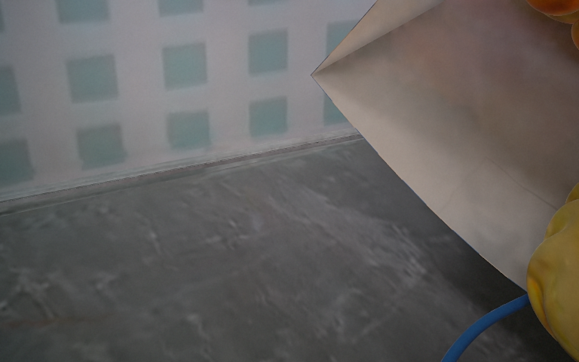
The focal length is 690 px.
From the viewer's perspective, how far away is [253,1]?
460 mm

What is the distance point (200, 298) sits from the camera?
29.9cm

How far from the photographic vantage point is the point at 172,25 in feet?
1.459

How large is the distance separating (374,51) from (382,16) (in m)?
0.022

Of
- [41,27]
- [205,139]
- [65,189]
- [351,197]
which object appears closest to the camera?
[351,197]

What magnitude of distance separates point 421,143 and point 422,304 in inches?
3.29

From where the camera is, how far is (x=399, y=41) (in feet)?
0.927

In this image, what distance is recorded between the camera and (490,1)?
358 mm

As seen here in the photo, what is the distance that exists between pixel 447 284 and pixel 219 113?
0.236 metres

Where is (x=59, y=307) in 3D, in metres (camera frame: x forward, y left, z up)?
(0.293, 0.097, -0.053)

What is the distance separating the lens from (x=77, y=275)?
1.022ft

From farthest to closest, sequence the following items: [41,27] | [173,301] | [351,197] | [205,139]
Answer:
[205,139], [41,27], [351,197], [173,301]

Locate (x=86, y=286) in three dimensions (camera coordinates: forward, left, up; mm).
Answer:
(305, 89, -47)

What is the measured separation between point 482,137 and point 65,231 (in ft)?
0.667

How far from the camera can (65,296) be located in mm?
299

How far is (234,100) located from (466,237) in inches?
11.39

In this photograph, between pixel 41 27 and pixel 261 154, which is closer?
pixel 41 27

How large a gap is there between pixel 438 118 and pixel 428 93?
12 millimetres

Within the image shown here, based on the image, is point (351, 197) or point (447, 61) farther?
point (351, 197)

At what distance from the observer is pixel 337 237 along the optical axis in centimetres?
34.0

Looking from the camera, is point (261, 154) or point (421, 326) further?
point (261, 154)

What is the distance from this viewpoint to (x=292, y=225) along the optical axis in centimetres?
34.8

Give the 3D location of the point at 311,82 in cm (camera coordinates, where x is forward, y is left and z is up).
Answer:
(50.8, -1.6, 7.2)
